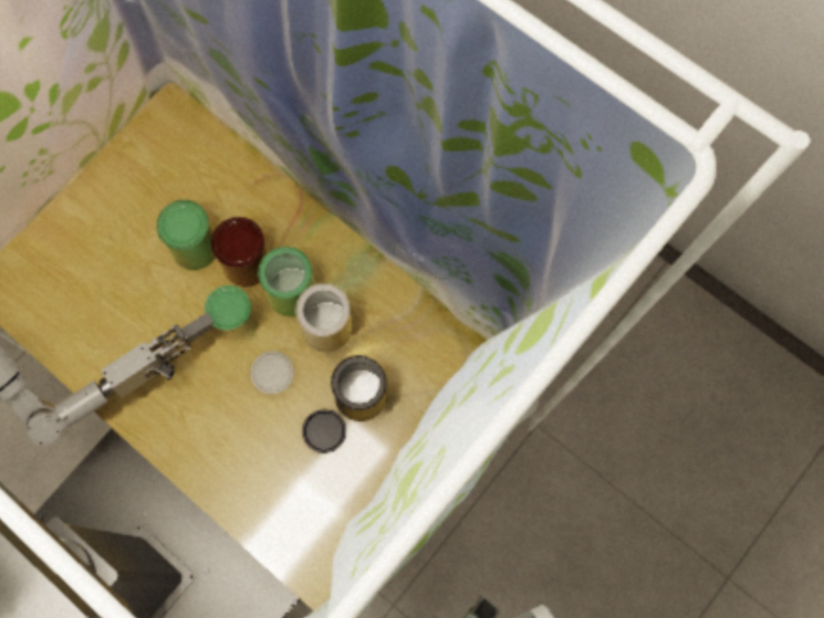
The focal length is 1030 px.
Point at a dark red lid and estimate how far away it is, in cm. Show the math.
Pixel: (244, 246)
Opposite edges: (215, 240), (260, 240)
Span in the image = 260 - 215 = 45 px
Physical span: about 8.7 cm
Depth = focal length * physical span / span in the image = 1030 * 8.7 / 45 = 199.1 cm
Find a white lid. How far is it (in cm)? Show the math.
Pixel: (276, 373)
Opposite edges: (257, 388), (287, 357)
Span in the image = sqrt((287 - 257)^2 + (388 - 357)^2) = 43 px
Physical span: about 8.6 cm
Depth = focal length * physical span / span in the image = 1030 * 8.6 / 43 = 206.0 cm
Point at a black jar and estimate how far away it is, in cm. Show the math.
Pixel: (360, 373)
Opposite edges: (331, 388), (385, 388)
Span in the image = 385 - 331 = 54 px
Physical span: about 9.9 cm
Depth = focal length * physical span / span in the image = 1030 * 9.9 / 54 = 188.8 cm
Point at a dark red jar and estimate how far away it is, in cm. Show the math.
Pixel: (237, 276)
Opposite edges: (217, 260), (266, 243)
Span in the image = sqrt((266 - 217)^2 + (260 - 243)^2) = 52 px
Physical span: about 9.9 cm
Depth = focal length * physical span / span in the image = 1030 * 9.9 / 52 = 196.1 cm
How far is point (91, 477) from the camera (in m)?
2.327
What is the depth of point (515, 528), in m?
2.669
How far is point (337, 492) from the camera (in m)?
1.991
